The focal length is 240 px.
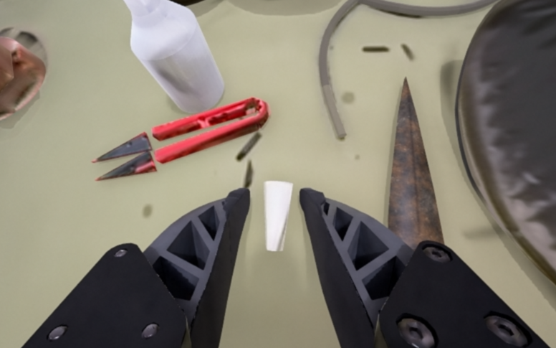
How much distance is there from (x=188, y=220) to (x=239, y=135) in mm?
75

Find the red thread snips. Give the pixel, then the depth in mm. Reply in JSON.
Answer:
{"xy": [200, 140], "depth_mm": 141}

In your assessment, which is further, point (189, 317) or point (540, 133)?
point (540, 133)

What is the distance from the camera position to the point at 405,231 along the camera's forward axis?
0.384 feet

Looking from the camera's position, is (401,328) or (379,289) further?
(379,289)

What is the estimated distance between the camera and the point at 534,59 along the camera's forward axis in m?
0.094

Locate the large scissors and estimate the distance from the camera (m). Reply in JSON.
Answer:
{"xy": [415, 222], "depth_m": 0.118}

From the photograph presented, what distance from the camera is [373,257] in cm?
7.7

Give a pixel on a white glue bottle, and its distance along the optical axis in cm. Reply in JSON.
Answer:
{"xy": [180, 44], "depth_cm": 10.9}

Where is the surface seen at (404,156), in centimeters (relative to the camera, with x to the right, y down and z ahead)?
(6.5, -1.0, 12.7)

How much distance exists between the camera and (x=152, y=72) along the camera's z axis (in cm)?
12.1

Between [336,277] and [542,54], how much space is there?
113mm

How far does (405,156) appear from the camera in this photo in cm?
12.7

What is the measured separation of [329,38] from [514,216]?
0.451 feet

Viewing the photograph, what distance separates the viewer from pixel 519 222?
11.0cm

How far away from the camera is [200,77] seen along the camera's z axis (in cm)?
13.0

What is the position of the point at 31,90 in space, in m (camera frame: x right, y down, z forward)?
(-0.186, -0.064, 0.172)

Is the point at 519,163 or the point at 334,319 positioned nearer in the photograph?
the point at 334,319

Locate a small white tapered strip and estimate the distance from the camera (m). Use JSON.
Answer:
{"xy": [279, 207], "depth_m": 0.122}

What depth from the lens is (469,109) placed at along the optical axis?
0.121m

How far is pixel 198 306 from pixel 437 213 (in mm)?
115
